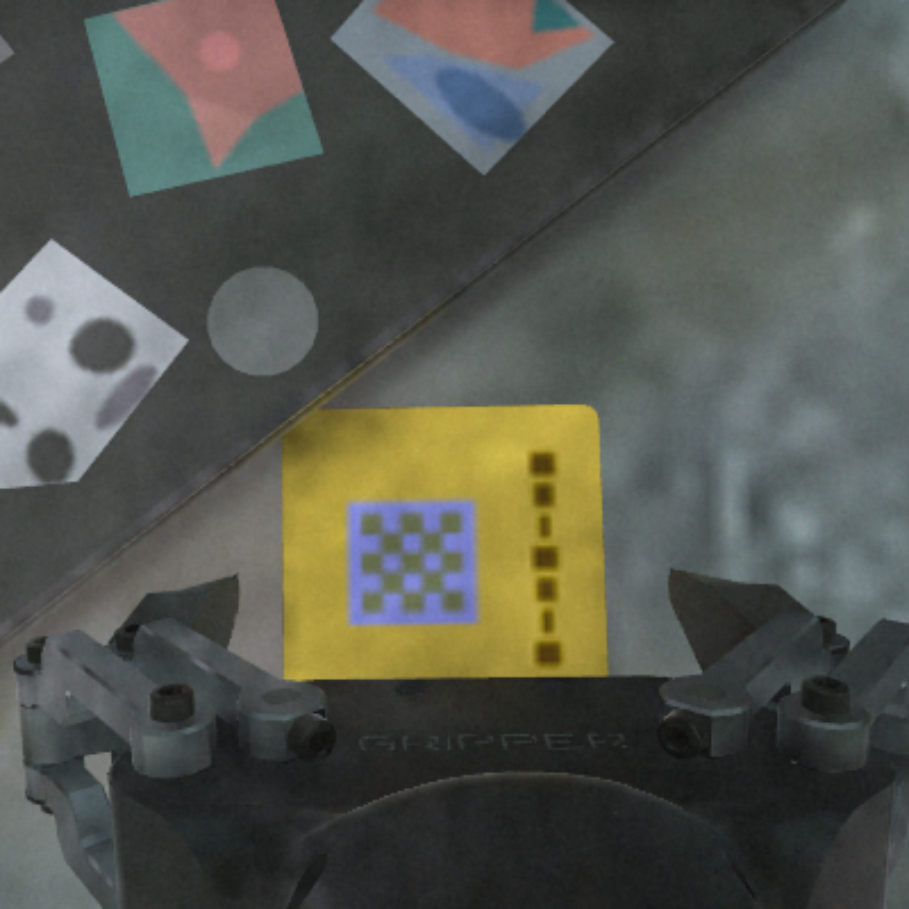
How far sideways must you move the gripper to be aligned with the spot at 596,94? 3.5 cm to the right, roughly.
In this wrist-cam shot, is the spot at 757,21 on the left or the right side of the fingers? I'm going with right.
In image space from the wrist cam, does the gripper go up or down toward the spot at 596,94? That's a move up.
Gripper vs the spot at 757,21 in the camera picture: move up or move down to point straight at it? Camera frame says up.
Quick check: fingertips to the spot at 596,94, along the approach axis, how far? 2.5 cm or so.
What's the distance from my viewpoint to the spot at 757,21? About 23.9 cm from the camera.
